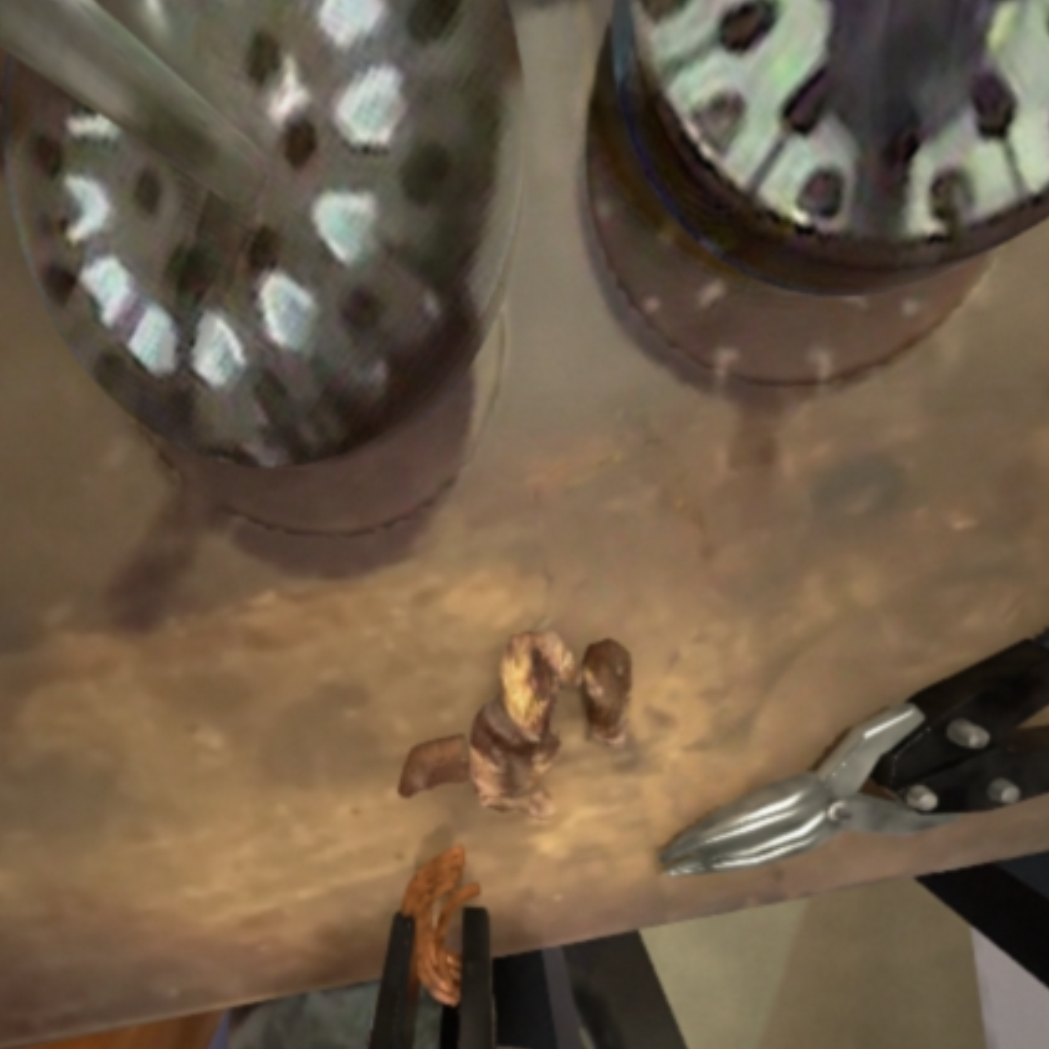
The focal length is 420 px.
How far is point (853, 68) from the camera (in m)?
0.11
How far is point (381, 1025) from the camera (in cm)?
7.8
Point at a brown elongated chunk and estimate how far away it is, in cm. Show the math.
Pixel: (607, 669)
Edges: (606, 638), (606, 745)
Apparent span = 745 - 638 = 107 px
Physical span ≈ 4.3 cm
Distance = focal length * physical span / apparent span = 420 * 4.3 / 107 = 16.9 cm
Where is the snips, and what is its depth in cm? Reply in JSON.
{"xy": [948, 774], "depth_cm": 16.1}
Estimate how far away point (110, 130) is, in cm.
11.1
